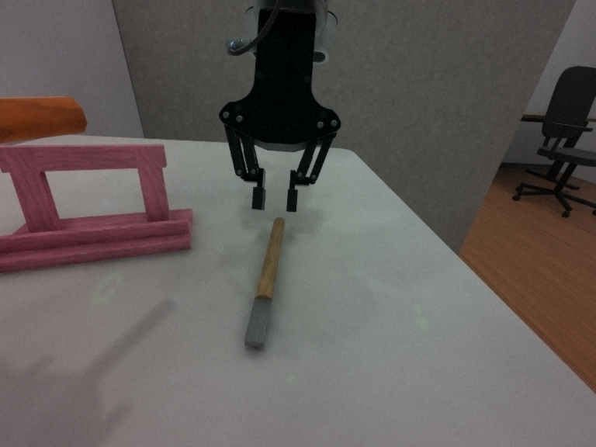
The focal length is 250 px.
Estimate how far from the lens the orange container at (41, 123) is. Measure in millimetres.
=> Looks like 67 millimetres.
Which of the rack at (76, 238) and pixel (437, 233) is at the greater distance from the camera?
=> Pixel (437, 233) is more distant.
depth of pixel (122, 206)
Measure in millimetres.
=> I'd estimate 253 millimetres.
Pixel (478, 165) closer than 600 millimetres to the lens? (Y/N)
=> N
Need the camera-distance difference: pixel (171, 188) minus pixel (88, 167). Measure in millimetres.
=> 116 millimetres, approximately.
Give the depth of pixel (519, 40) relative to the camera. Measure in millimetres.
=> Pixel (519, 40) sits about 771 millimetres away.
